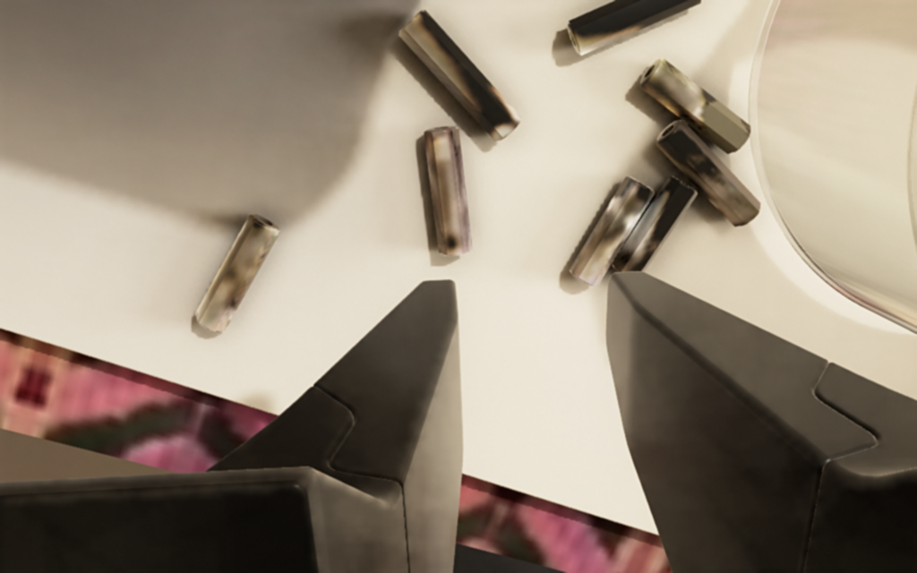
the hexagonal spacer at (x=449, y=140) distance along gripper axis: 56 mm.
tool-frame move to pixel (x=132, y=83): Left: 66 mm, then up: 14 mm, then forward: 64 mm.
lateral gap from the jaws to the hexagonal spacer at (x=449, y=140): Left: 9 mm.
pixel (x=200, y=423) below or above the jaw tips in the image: Below.
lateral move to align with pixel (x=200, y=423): Left: 62 mm.
